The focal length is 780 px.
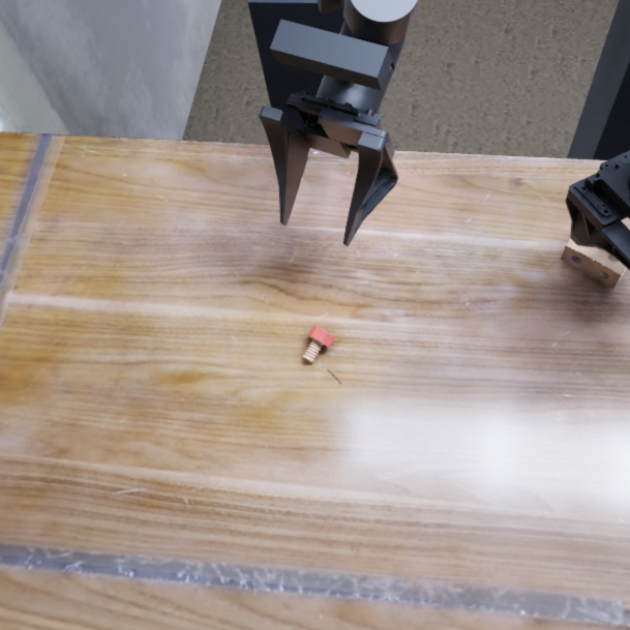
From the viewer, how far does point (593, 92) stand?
4.087ft

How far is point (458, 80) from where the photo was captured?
201.3cm

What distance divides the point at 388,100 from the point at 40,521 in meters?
1.54

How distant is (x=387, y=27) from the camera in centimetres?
60.8

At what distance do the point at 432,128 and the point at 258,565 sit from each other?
4.827ft

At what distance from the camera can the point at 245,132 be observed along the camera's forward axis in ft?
6.58

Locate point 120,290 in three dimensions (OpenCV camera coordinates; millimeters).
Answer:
(-211, -27, 843)

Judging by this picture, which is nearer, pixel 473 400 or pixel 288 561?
pixel 288 561

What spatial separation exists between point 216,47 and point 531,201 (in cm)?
152.4

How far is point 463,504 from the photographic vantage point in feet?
2.35

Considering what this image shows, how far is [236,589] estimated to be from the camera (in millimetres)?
703

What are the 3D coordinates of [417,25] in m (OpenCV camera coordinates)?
(0.278, -0.787, 2.104)

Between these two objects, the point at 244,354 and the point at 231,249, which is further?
the point at 231,249

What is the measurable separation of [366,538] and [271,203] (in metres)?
0.38

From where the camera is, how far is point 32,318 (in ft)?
2.75

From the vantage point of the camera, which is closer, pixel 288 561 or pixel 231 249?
pixel 288 561

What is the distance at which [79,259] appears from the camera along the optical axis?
0.86 m
